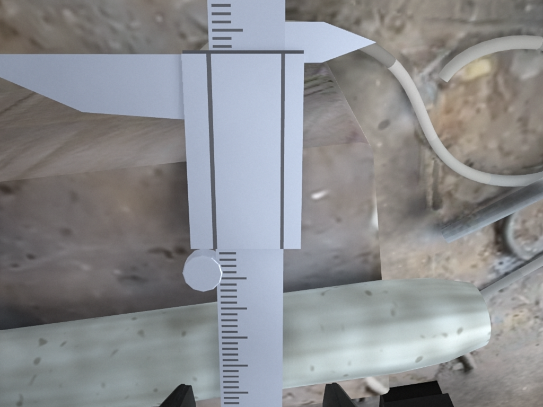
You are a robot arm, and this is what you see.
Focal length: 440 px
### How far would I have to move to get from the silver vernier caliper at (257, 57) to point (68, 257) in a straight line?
about 9.2 cm

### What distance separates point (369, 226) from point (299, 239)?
about 3.6 cm

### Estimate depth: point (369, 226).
about 15.4 cm

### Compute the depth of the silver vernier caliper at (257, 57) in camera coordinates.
about 11.6 cm

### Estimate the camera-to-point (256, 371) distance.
about 14.2 cm

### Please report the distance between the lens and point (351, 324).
about 14.8 cm

